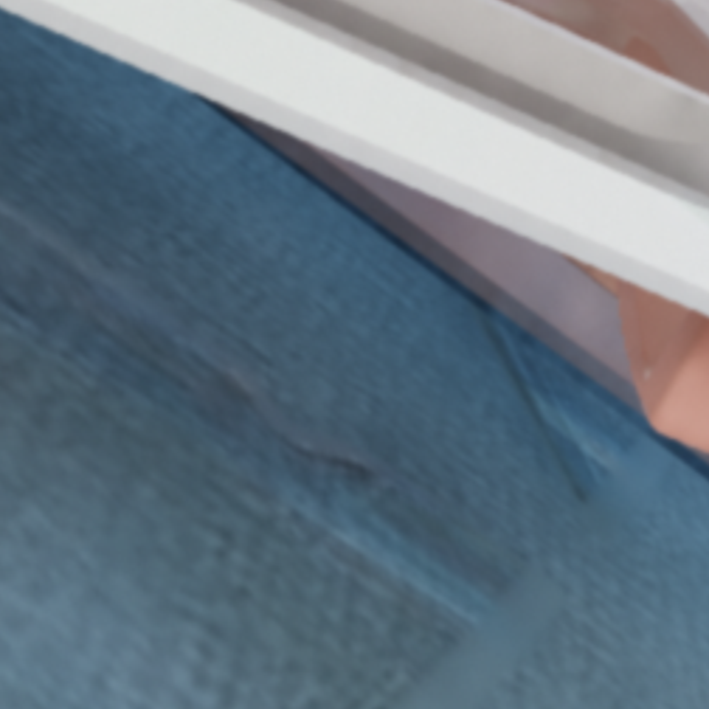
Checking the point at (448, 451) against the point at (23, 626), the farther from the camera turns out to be the point at (448, 451).
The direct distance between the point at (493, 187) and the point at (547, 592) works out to 27.4 cm.
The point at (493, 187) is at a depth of 9.0 cm.
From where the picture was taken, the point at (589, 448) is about 44.8 cm away.
